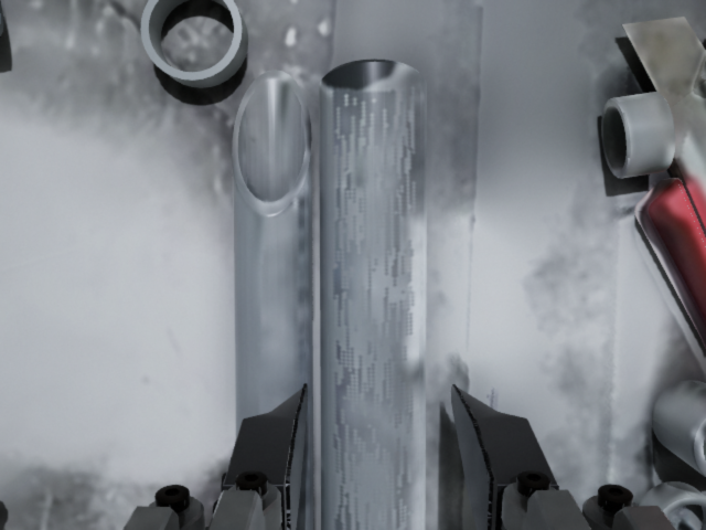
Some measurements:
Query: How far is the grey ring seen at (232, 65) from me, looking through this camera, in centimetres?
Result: 21.3 centimeters
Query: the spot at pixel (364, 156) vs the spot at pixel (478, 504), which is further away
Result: The spot at pixel (364, 156)
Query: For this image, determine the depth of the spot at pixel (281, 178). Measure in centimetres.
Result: 22.1 centimeters
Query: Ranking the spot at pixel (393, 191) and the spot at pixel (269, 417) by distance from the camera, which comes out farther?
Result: The spot at pixel (393, 191)
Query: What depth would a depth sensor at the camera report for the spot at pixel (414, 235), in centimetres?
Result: 20.1 centimeters
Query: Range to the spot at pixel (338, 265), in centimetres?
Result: 20.0 centimeters
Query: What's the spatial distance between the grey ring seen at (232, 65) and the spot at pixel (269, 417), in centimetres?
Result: 9.8 centimeters
